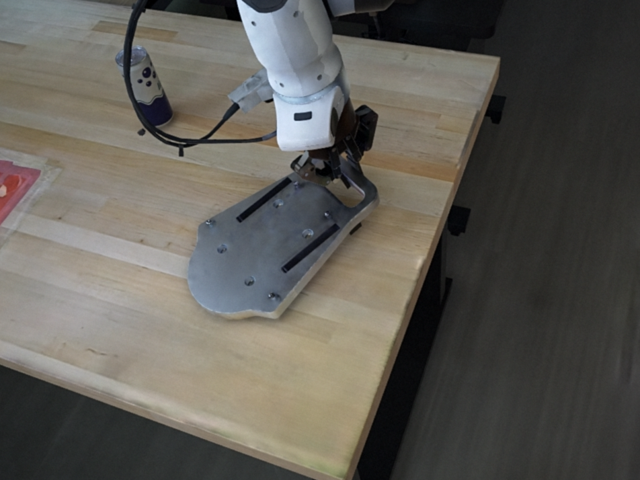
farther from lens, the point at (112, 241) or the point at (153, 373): point at (112, 241)
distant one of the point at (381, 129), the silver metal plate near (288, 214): point at (381, 129)
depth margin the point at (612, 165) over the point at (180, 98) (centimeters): 72
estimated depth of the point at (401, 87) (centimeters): 110
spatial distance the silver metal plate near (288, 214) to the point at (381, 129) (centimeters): 24
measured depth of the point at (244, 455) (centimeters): 151
